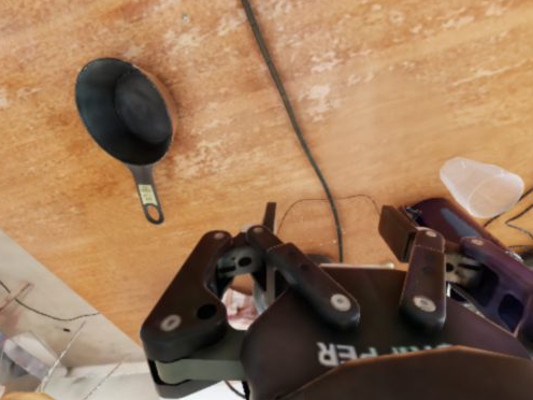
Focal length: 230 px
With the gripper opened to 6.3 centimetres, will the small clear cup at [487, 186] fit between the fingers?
Yes
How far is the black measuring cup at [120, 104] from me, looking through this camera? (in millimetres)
236 millimetres or so.
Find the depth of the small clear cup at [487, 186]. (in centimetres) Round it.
Estimated at 25 centimetres.
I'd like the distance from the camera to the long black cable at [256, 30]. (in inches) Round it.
The depth is 8 inches.
